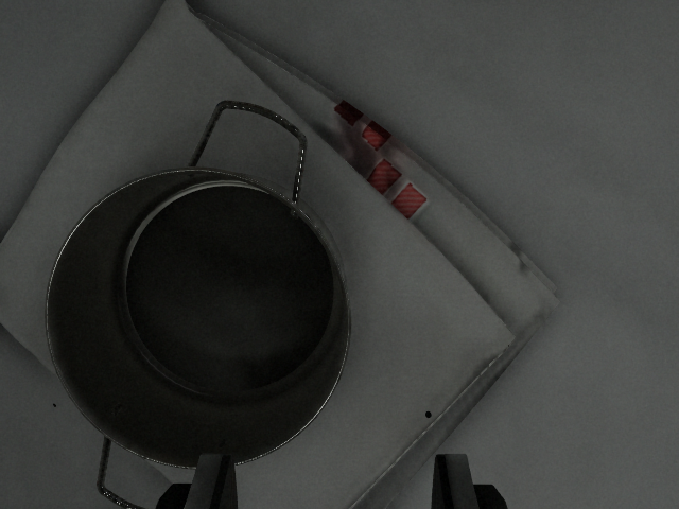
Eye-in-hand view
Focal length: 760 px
- How far does pixel (x=644, y=105) sit from pixel (x=211, y=395), in millimeters? Just the number.
= 203
- Does pixel (x=278, y=107) sit beyond the 100 mm mark from the camera? True or false?
= True
- Distance between the steel pot at pixel (x=195, y=294) and pixel (x=383, y=351) please
Measure in millimeters. Just the number.
= 75
- What is the distance between the camera and the steel pot at pixel (x=195, y=294), in millimeters? Just the number.
= 290
- What's the distance from my viewpoint to pixel (x=251, y=329), in millimeters? Just the number.
= 291
